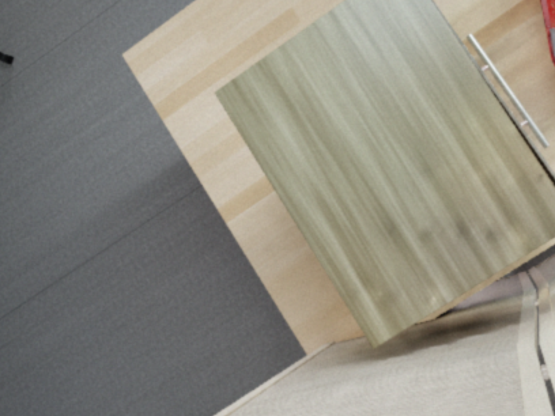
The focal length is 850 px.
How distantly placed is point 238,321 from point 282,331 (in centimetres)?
13.2

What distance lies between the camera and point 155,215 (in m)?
2.530

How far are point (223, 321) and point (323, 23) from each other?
1.470m

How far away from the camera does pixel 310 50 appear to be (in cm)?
113.4

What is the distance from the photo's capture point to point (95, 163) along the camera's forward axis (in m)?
2.583

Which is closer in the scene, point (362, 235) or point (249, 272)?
point (362, 235)

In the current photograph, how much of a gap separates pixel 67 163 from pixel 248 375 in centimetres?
83.8

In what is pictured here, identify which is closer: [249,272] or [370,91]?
[370,91]

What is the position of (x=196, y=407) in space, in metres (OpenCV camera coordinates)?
(-0.236, 0.582, 2.484)

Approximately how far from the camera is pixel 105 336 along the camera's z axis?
8.409ft

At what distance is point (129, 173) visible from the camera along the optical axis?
255.4 centimetres

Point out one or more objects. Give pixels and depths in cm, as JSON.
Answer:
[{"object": "basket", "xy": [554, 11], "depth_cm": 146.5}]

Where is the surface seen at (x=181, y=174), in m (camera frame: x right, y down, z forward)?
(-0.279, -0.097, 2.512)

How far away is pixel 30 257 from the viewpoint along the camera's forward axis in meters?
2.632

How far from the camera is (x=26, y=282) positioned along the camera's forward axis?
2634 mm

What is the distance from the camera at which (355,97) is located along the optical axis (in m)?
1.116

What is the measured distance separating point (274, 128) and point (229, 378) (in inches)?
57.23

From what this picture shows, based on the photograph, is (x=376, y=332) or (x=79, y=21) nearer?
(x=376, y=332)
